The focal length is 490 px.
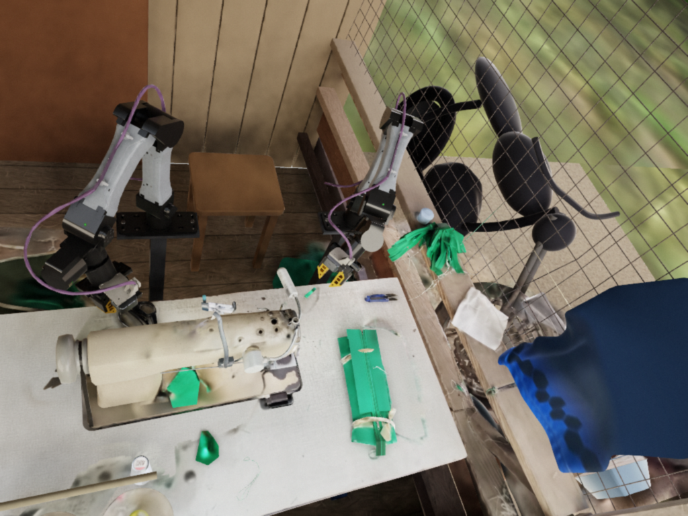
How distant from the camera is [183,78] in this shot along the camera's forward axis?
2033mm

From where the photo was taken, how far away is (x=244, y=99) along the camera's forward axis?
86.70 inches

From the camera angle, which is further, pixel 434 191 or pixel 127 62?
pixel 434 191

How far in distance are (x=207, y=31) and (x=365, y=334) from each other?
4.449ft

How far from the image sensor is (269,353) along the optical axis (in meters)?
1.075

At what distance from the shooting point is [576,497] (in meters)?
1.196

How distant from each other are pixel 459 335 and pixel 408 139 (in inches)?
23.10

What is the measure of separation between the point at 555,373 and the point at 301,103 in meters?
1.682

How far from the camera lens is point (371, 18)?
201.6 centimetres

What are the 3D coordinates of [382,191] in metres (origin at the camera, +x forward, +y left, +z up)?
(1.232, -0.098, 0.168)

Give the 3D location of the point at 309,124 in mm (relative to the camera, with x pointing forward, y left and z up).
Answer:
(2432, 173, 667)

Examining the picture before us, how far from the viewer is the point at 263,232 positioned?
2.043m

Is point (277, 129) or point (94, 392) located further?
point (277, 129)

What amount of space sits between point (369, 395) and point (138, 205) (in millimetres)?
748

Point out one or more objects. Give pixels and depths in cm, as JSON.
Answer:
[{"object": "large dark tailor scissors", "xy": [136, 314], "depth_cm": 116.8}, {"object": "white cloth square", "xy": [478, 326], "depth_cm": 142.2}, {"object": "green fabric scrap", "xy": [185, 383], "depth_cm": 112.4}]

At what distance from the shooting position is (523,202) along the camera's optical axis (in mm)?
1970

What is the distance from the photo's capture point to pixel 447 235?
155.9 centimetres

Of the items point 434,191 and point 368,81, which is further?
point 434,191
